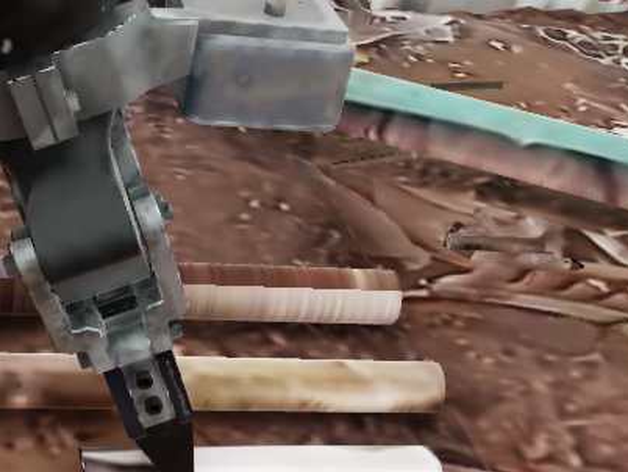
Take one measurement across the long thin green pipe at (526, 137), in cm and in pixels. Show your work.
True size ≈ 3.1 cm
Edge pixels: (515, 179), (533, 114)
Size in the image = √((533 - 515)² + (179 - 114)²) = 67 px
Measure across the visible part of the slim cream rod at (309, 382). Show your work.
True size ≈ 1.8 cm
Edge pixels: (309, 410), (310, 359)
Size in the image = √((310 - 309)² + (410 - 359)²) = 51 px
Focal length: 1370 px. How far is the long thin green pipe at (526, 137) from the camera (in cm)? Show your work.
Distance = focal length × true size / size in the image = 1370 × 3.1 / 67 = 63.4 cm
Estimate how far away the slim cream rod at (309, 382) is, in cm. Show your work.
Distance = focal length × true size / size in the image = 1370 × 1.8 / 51 = 48.4 cm
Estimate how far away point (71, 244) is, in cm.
32.5
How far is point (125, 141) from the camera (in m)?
0.388
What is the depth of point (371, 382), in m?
0.479
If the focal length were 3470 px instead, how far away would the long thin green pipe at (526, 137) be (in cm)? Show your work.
Distance = focal length × true size / size in the image = 3470 × 3.1 / 67 = 160.6 cm
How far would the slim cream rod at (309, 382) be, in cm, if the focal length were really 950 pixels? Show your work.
Distance = focal length × true size / size in the image = 950 × 1.8 / 51 = 33.5 cm
